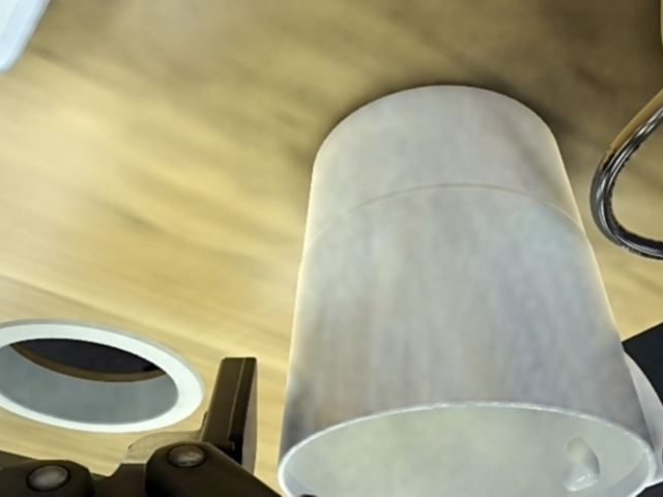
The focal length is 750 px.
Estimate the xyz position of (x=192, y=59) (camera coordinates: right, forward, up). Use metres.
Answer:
(-0.032, 0.168, 0.043)

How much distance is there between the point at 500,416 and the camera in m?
0.188

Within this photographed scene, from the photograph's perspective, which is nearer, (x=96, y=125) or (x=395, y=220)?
(x=395, y=220)

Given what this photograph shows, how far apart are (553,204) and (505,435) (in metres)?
0.062

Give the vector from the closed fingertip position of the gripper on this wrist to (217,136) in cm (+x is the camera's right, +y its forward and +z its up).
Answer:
(-5.6, 2.0, 5.8)

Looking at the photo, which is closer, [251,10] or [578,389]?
[578,389]

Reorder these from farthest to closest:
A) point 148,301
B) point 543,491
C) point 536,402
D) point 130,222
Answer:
1. point 148,301
2. point 130,222
3. point 543,491
4. point 536,402

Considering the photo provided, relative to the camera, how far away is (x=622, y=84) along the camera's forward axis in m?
0.173

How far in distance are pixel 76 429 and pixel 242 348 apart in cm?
11.0

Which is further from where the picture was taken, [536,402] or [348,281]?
[348,281]

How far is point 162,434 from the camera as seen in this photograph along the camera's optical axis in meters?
0.124

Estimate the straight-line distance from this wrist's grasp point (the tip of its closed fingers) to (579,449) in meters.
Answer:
0.033

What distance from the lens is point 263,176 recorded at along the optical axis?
199mm

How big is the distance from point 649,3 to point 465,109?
0.138ft

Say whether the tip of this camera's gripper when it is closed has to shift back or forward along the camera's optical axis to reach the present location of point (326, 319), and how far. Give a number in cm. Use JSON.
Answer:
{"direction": "back", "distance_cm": 2.4}

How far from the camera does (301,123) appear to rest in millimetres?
184

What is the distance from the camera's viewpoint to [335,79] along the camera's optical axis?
17.3 cm

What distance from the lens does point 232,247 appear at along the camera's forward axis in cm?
22.5

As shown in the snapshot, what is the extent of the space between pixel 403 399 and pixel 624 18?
96 mm

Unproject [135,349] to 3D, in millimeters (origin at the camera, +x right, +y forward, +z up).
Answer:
(-72, 272, -37)

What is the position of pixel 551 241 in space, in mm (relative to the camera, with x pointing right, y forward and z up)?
(43, 146, 1)

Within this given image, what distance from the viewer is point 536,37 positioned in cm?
16.3

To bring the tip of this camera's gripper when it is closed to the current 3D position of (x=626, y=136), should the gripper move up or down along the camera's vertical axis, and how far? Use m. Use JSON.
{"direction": "up", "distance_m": 0.049}

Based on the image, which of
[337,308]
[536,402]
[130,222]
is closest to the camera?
[536,402]

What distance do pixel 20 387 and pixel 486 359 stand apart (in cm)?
25.1

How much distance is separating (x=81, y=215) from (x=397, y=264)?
0.113 meters

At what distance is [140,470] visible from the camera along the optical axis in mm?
114
